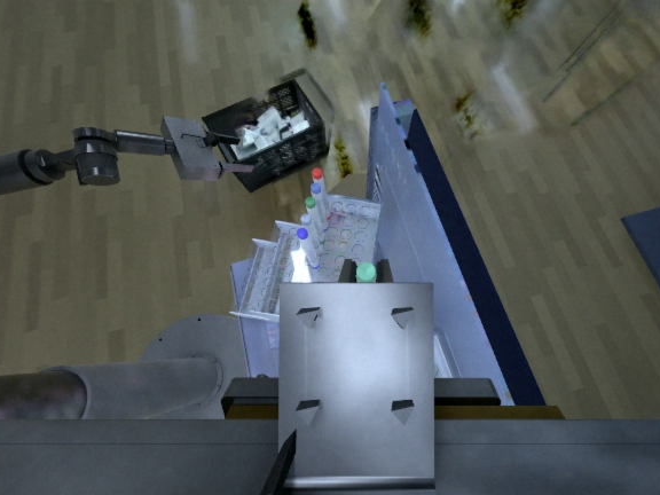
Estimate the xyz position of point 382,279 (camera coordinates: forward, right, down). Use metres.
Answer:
(0.143, 0.027, 0.015)

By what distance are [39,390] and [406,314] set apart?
32.19 inches

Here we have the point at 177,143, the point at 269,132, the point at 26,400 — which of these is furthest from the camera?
the point at 269,132

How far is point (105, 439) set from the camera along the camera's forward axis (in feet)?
0.225

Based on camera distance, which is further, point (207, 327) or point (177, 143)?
point (207, 327)

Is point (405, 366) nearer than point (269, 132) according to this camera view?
Yes

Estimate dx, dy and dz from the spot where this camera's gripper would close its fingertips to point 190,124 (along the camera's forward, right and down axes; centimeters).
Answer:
(66.2, -36.3, -33.0)

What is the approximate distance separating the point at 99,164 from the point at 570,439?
804mm

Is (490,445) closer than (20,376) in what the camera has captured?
Yes

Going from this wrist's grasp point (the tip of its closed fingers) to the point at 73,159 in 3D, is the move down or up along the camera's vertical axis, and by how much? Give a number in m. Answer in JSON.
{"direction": "up", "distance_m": 0.189}

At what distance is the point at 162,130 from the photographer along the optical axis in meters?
0.816

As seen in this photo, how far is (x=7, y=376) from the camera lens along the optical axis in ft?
2.023

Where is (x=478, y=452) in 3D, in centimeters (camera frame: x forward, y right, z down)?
(5.5, 2.9, 4.0)

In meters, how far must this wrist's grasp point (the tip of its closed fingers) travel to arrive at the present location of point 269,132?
1.718

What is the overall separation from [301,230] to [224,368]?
1163mm

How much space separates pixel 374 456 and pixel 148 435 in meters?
0.047

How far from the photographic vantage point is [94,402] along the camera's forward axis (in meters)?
0.708

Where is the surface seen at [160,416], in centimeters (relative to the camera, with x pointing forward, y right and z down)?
(124.2, -61.6, 64.0)

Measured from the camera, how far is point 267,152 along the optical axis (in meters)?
1.613

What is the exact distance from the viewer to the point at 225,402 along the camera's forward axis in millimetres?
80

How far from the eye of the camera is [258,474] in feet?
0.189

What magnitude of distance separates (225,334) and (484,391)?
136.2cm

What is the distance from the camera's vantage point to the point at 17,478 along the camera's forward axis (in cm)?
6.3

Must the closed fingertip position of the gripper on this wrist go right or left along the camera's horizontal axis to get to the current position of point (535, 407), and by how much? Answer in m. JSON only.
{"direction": "right", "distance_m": 0.028}

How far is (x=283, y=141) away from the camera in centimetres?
158.5

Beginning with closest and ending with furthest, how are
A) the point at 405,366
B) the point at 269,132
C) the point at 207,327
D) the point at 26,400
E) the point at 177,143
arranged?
the point at 405,366
the point at 26,400
the point at 177,143
the point at 207,327
the point at 269,132

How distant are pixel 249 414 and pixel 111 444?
0.026 m
